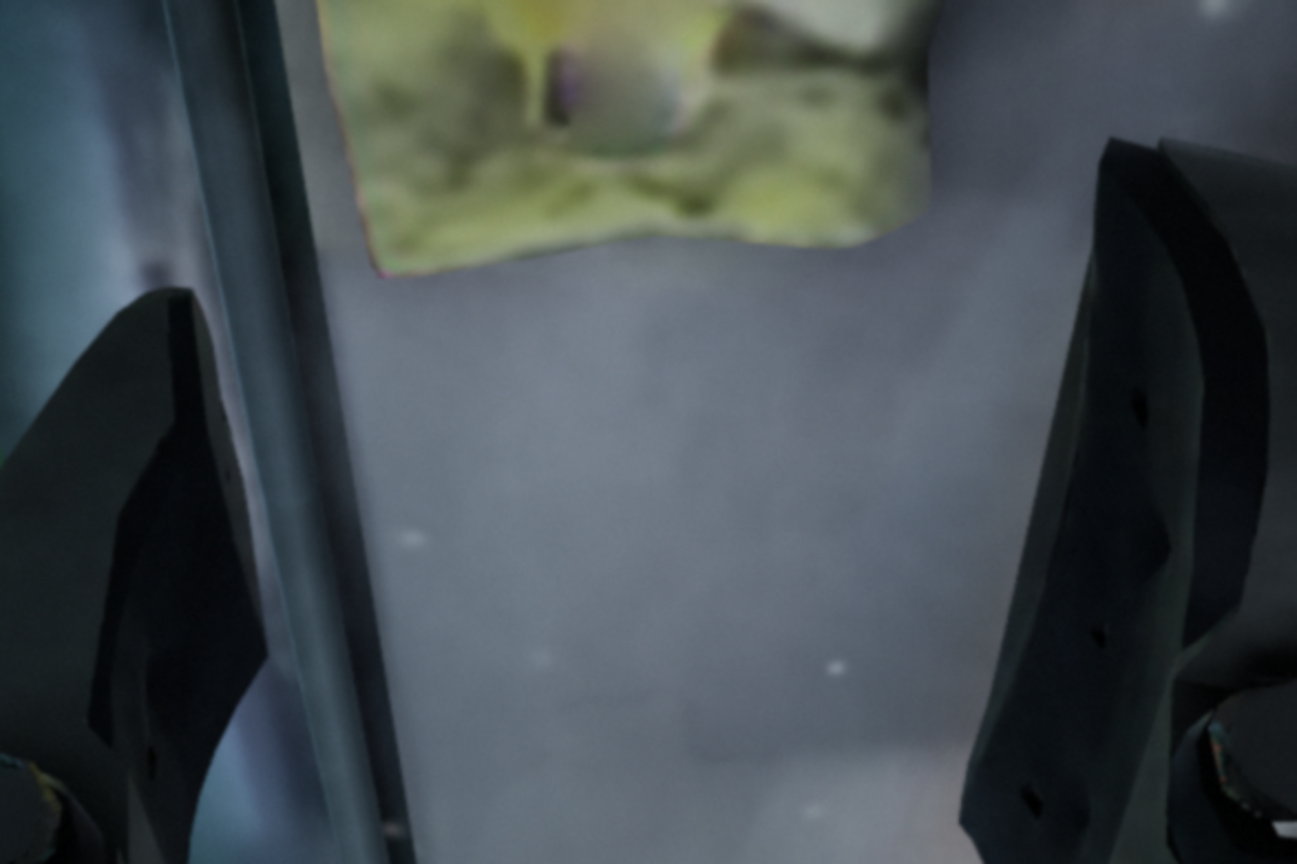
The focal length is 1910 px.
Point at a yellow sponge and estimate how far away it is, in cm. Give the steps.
Location: (770, 9)
Edges: (322, 51), (927, 51)
Size in the image = 927 − 322 = 605 px
Actual size ≈ 4.2 cm
Distance from the camera = focal length × actual size ÷ size in the image = 1910 × 4.2 ÷ 605 = 13.3 cm
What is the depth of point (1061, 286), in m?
0.165
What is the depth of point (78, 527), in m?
0.104
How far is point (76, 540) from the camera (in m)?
0.104
